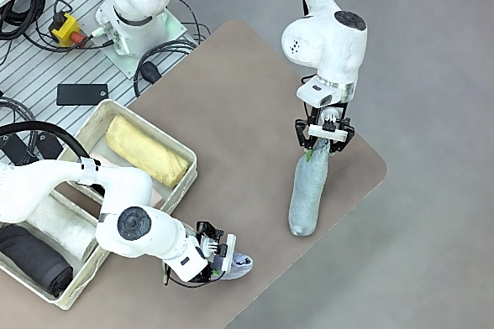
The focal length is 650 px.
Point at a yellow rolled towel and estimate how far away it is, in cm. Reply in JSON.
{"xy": [118, 138], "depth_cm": 161.7}
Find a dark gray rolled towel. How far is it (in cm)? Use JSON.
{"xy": [48, 261], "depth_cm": 156.4}
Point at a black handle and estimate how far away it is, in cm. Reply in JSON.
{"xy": [151, 69], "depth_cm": 185.8}
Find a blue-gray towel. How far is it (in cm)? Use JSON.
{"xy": [304, 175], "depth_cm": 155.5}
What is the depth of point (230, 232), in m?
1.656
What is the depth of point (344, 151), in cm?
169.5
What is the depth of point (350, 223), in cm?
255.9
